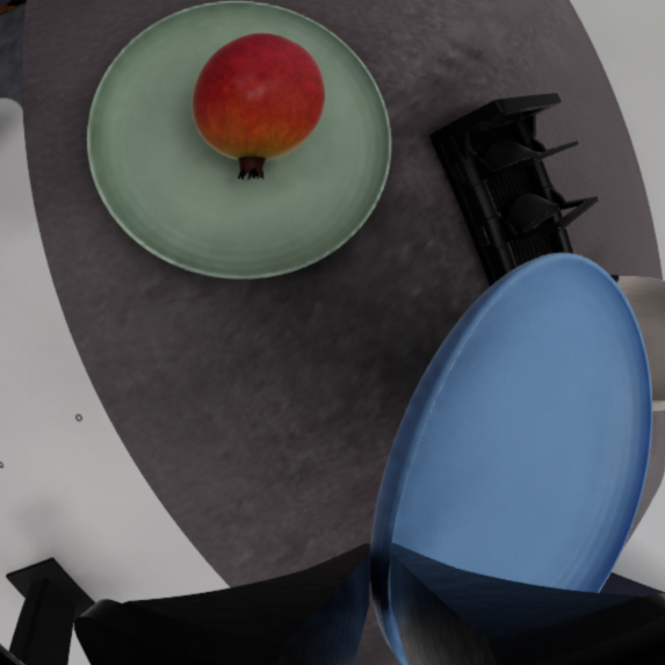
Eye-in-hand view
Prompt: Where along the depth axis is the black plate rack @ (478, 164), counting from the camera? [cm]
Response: 26.1 centimeters

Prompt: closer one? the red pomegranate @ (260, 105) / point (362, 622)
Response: point (362, 622)

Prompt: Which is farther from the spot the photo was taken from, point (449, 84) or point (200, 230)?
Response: point (449, 84)

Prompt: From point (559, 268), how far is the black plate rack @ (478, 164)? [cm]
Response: 17.4 centimeters

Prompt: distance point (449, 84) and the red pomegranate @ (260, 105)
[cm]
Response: 24.2 centimeters

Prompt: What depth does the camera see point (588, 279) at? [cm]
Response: 14.1 centimeters

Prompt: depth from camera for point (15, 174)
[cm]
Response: 16.1 centimeters

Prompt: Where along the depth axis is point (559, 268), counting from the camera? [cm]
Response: 13.1 centimeters

